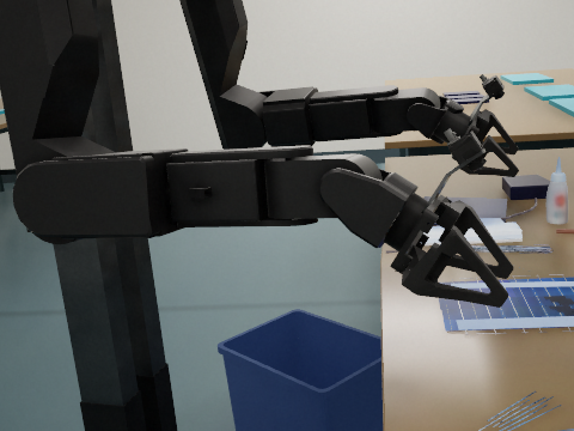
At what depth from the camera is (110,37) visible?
3.498ft

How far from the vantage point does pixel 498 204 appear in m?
1.436

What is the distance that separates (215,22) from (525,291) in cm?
64.7

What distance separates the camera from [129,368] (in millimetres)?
1118

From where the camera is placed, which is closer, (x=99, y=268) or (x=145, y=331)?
(x=99, y=268)

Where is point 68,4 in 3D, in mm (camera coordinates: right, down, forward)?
(-229, -222, 745)

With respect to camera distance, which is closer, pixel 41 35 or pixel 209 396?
pixel 41 35

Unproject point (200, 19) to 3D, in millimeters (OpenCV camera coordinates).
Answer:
(-142, -321, 1153)

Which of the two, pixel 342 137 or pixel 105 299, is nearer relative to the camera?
pixel 105 299

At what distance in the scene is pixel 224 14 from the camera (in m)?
1.145

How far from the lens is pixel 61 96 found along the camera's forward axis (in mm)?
774

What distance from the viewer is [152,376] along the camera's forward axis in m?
1.188

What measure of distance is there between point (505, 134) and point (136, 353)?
2.391 ft

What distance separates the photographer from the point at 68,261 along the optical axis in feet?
3.469

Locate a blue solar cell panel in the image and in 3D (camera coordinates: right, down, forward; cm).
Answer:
(513, 307), at (31.0, 12.5, 93.8)

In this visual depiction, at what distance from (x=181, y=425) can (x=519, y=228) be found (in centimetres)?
130.8

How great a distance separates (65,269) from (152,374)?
0.246 metres

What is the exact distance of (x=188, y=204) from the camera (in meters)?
0.722
